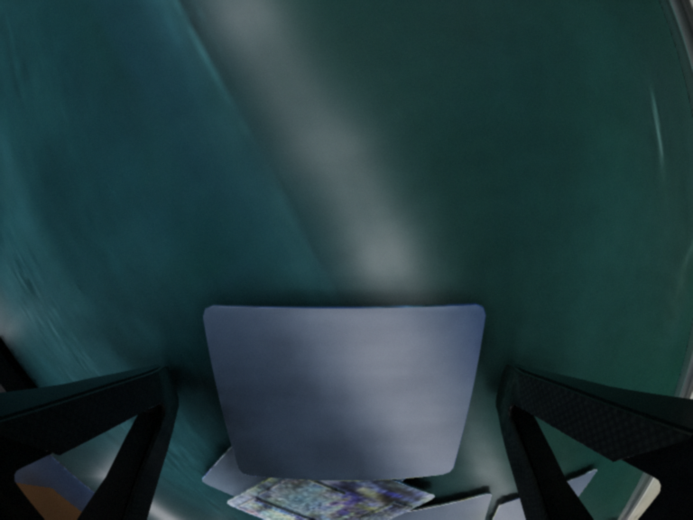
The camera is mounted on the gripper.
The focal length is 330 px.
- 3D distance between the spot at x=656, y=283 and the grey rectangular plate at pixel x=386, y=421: 0.097 m.
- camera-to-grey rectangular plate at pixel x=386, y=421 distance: 0.078 m.
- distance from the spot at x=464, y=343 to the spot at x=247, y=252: 0.054 m.
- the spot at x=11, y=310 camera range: 0.078 m.
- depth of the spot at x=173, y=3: 0.048 m.
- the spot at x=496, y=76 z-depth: 0.056 m.
